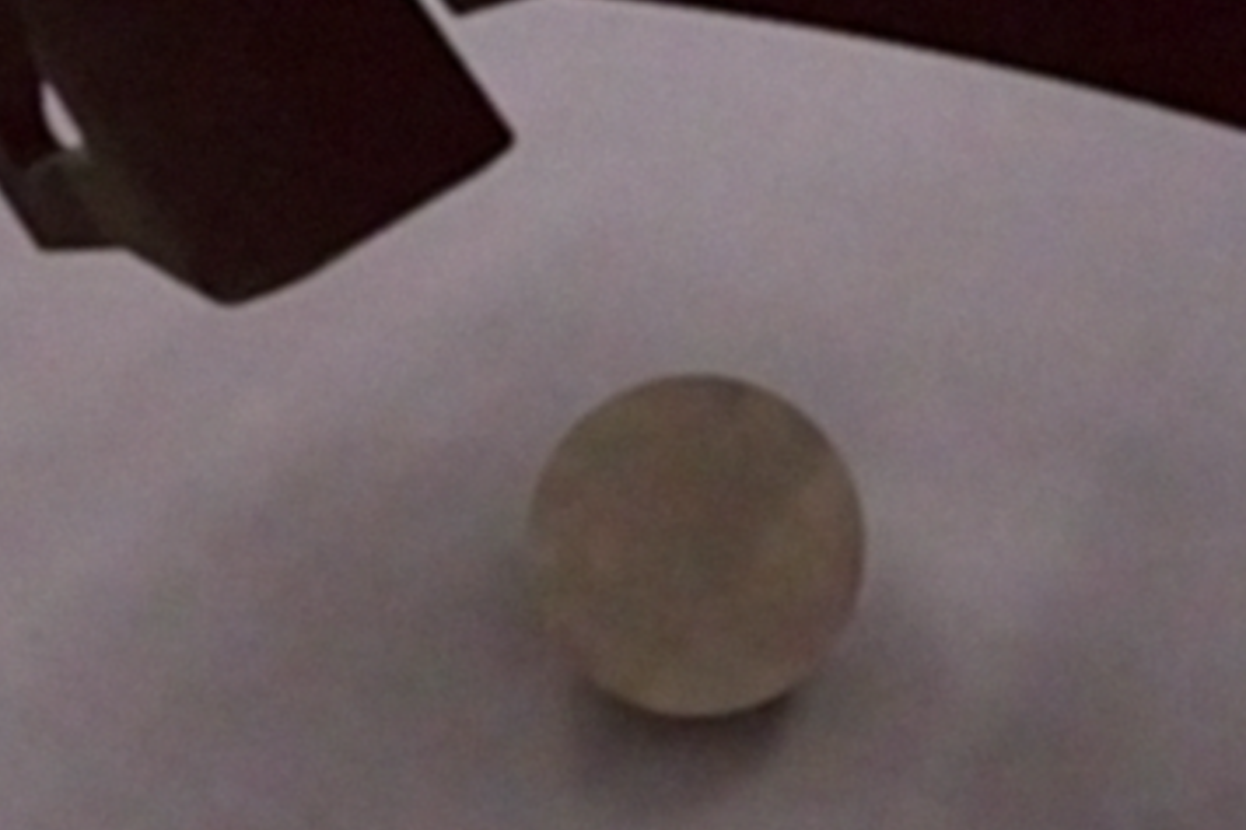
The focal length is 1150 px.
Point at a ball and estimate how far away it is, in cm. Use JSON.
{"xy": [757, 527], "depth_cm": 11.7}
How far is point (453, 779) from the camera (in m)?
0.14
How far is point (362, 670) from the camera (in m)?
0.15
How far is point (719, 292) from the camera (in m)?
0.22
